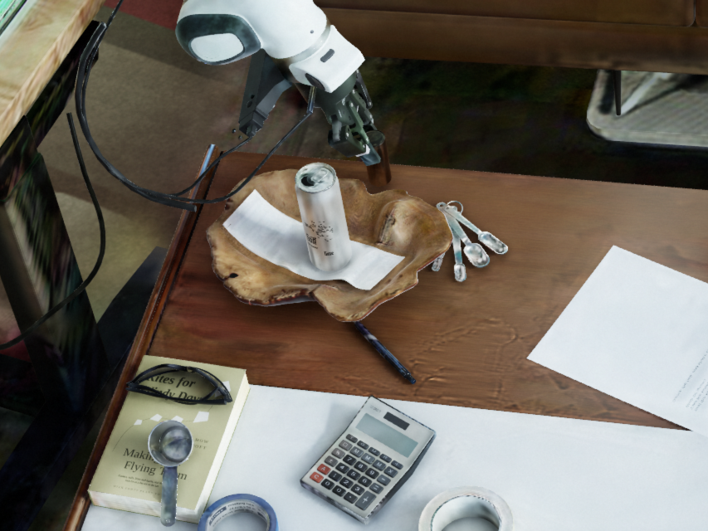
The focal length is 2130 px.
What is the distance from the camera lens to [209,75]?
3669 millimetres

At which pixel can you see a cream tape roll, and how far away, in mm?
(455,506), 2488 mm

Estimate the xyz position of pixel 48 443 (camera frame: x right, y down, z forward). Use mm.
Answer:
(-431, 252, 3013)

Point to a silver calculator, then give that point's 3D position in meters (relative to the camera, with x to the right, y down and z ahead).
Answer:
[373,476], at (0.024, 0.252, 2.545)

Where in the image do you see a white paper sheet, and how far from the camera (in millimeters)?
[651,333], 2657 millimeters

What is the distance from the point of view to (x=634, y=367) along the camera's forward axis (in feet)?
8.615

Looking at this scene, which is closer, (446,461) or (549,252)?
(446,461)

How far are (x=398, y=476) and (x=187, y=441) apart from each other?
0.850 feet

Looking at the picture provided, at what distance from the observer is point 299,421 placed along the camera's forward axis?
263.4cm

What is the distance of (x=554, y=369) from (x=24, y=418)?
945 millimetres

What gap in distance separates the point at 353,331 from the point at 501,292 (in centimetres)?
19.7

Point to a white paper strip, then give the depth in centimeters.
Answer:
(250, 229), 281.8 centimeters

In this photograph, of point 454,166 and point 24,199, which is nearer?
point 24,199

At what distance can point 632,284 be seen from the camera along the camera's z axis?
2714 mm

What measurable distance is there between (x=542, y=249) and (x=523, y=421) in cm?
28.2

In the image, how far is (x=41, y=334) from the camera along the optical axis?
2.903 m

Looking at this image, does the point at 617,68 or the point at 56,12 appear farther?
the point at 617,68

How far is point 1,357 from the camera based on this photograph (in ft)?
10.361

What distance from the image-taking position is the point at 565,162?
3.429m

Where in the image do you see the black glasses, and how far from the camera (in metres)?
[158,371], 2.656 metres

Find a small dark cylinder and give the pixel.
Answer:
(378, 171)

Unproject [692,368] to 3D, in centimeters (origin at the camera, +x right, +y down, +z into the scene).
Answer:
(41.6, 12.7, 261.3)

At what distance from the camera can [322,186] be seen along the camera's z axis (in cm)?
266.9
